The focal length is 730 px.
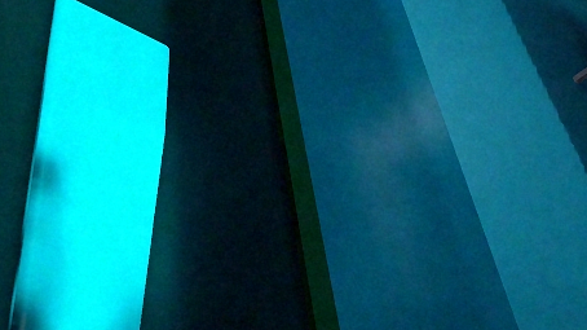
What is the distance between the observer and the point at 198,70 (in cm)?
117.6

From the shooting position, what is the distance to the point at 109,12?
43.66 inches

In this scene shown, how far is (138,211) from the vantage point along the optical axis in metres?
0.893

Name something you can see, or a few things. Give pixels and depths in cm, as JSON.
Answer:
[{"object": "bright cyan sheet", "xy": [84, 187], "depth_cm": 85.7}]

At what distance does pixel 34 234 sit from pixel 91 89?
258 mm

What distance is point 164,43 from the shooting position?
1158 mm

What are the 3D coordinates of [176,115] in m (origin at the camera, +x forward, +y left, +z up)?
(1.075, 0.175, 0.073)

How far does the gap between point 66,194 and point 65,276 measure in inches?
4.27

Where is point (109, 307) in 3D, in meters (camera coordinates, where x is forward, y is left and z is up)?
(0.784, 0.203, -0.156)

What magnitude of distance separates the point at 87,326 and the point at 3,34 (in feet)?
1.390

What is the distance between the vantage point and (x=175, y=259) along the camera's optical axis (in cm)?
91.2

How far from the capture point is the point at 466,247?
1388 millimetres

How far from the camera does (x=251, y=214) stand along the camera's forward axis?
3.480 ft

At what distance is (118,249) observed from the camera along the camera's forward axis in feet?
2.750

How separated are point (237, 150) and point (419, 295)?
373 millimetres
